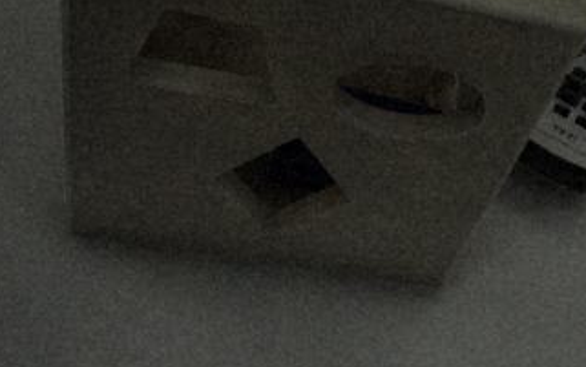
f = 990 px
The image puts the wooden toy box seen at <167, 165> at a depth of 33 cm.
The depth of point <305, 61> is 28 cm.
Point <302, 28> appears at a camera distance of 27 cm.
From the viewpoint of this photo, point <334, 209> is 34 cm away.
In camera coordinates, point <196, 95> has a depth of 30 cm.
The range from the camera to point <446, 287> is 38 cm.
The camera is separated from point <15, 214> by 37 cm.
